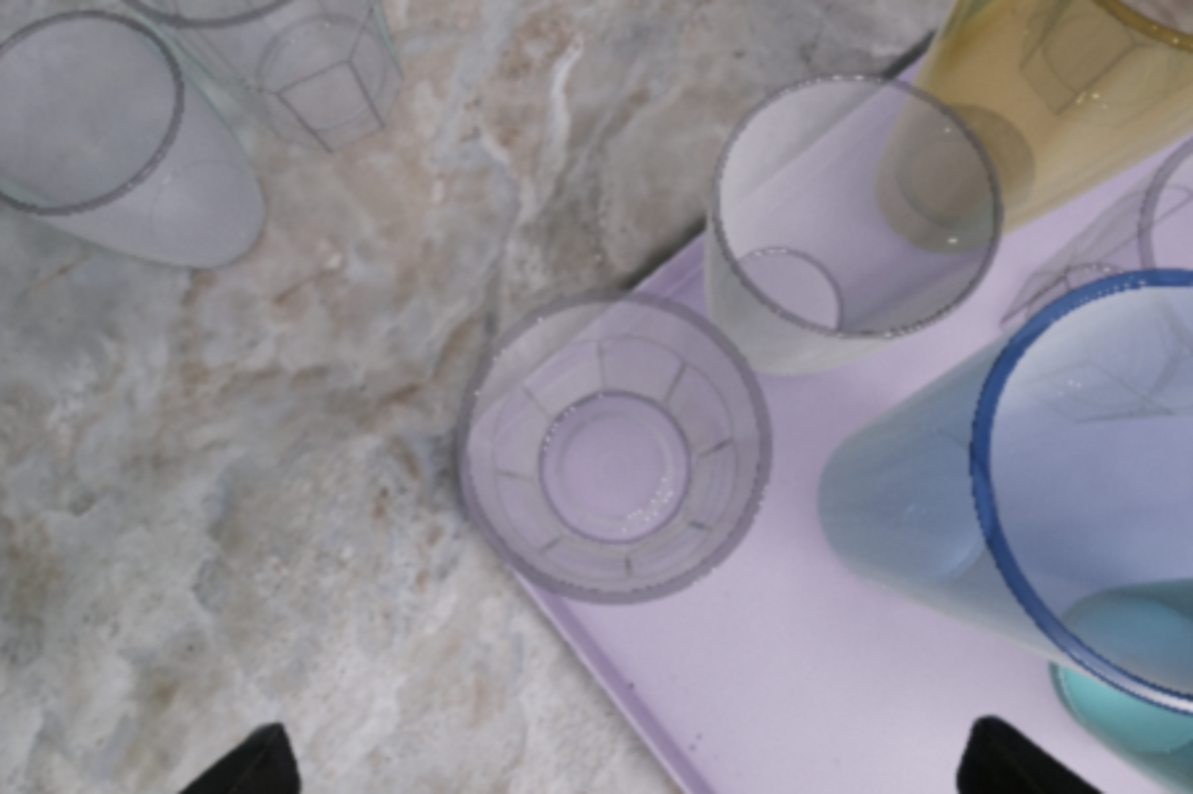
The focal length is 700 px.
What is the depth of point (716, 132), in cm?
30.4
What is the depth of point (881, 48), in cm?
30.9
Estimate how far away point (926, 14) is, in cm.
31.2
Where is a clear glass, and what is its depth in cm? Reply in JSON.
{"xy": [111, 148], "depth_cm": 27.9}
